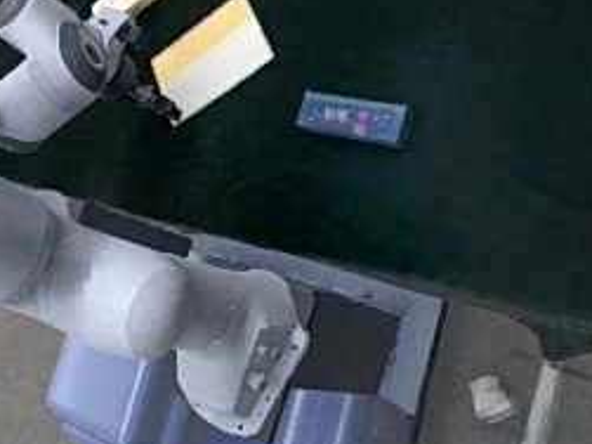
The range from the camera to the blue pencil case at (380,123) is 100.1 centimetres.
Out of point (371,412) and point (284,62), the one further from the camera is point (371,412).
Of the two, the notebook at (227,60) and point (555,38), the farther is the notebook at (227,60).
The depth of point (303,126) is 106.8 centimetres.
